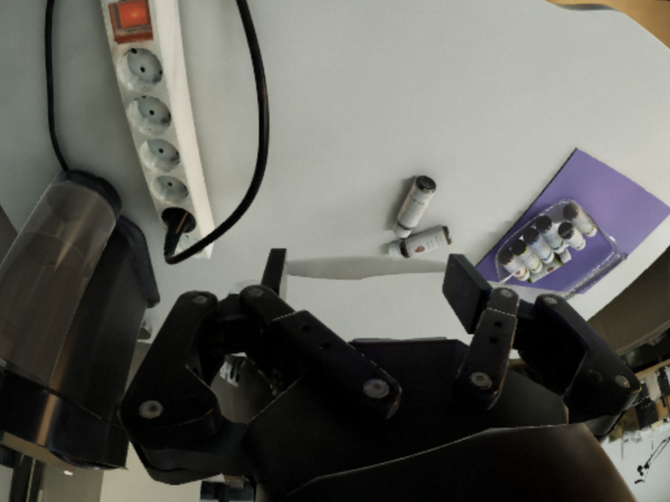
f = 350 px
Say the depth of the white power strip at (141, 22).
0.178m.
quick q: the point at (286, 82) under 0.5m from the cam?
yes
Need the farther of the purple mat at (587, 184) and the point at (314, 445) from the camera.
I think the purple mat at (587, 184).
